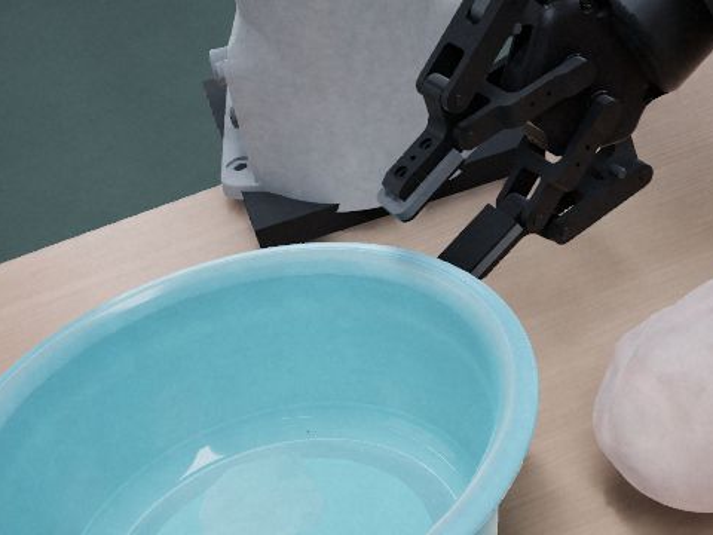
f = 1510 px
[INFO] foreground pick, the point at (695,525) vs the point at (251,88): The point at (695,525).
[INFO] the point at (3,323) z distance from camera: 86 centimeters.
[INFO] depth at the point at (707,137): 86 centimeters.
[INFO] the point at (324,150) camera depth: 84 centimeters.
[INFO] measured depth of the point at (581,254): 79 centimeters.
